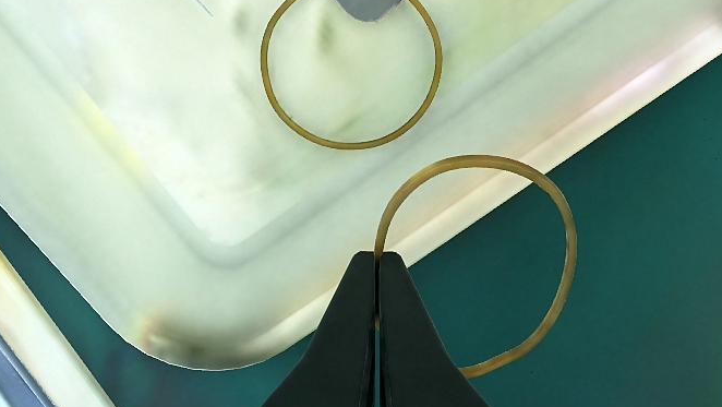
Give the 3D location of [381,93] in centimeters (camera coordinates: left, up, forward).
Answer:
(-0.5, 2.8, 17.9)

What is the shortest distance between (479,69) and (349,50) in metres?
0.033

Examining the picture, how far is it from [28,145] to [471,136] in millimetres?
107

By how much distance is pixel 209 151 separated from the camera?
0.185 meters

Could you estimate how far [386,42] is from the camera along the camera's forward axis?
176mm

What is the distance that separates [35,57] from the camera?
0.178 m

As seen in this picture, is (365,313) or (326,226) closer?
(365,313)

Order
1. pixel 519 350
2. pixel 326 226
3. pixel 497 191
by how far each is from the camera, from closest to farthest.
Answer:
1. pixel 519 350
2. pixel 497 191
3. pixel 326 226

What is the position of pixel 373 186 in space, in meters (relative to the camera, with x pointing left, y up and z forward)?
(-0.003, 0.005, 0.181)

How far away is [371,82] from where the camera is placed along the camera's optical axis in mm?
179

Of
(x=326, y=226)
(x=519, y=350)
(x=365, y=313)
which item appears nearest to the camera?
(x=365, y=313)

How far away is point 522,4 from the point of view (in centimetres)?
17.2

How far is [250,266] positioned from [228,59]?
0.055m

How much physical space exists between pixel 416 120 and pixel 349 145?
0.060 feet

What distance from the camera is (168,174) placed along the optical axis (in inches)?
7.35

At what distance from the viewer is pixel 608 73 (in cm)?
16.0

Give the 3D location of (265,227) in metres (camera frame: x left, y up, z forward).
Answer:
(0.026, -0.007, 0.190)

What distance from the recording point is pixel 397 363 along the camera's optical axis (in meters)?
0.082

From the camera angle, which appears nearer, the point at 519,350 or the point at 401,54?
the point at 519,350

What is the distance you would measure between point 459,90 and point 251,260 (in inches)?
2.84

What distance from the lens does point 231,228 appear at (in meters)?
0.190

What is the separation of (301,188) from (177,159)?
0.033m
